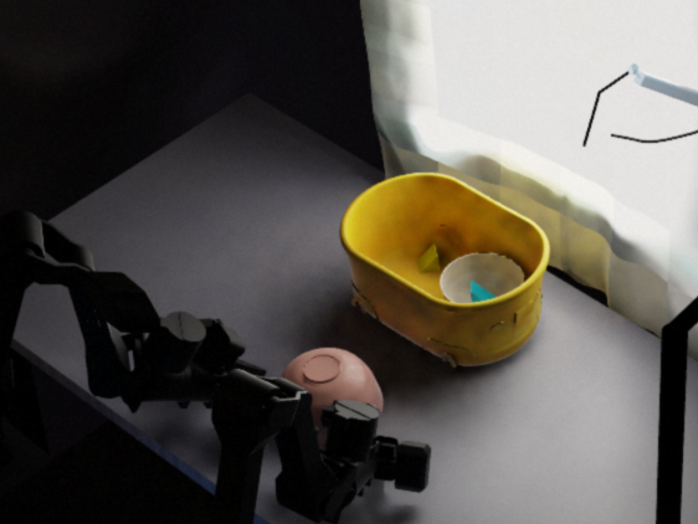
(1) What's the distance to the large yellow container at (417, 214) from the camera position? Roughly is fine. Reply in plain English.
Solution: It's 3.5 metres away.
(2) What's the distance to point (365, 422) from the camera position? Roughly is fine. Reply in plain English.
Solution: It's 3.0 metres away.
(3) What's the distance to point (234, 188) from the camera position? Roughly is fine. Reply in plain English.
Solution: It's 3.7 metres away.
